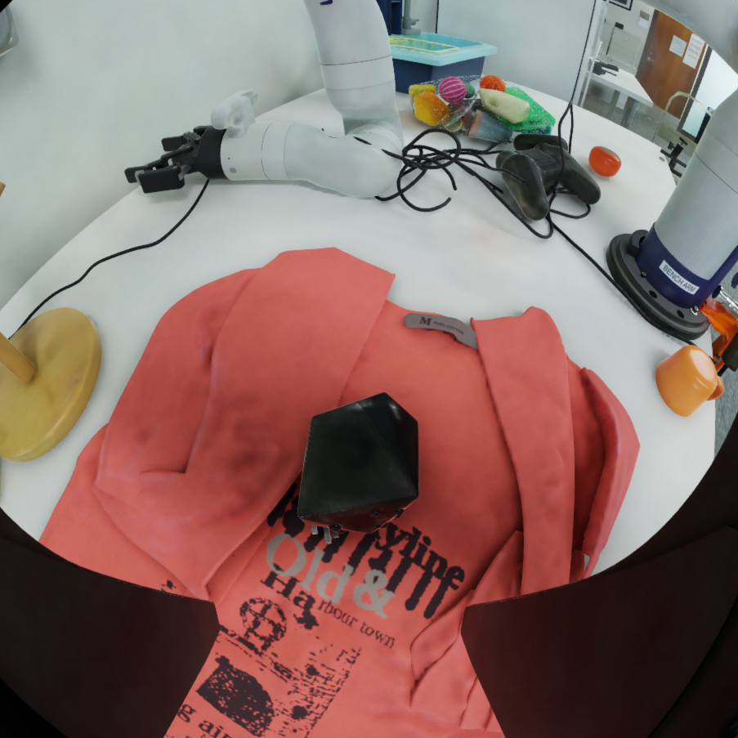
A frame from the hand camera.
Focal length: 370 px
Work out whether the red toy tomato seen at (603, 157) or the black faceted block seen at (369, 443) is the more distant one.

The red toy tomato

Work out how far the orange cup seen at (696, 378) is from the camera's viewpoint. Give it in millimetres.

Around 222 millimetres

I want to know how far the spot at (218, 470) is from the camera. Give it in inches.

Around 7.8 inches

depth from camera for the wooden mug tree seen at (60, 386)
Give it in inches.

Around 9.0 inches

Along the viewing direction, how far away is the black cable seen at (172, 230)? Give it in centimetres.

Around 35.0 centimetres

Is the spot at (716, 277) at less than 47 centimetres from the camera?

Yes

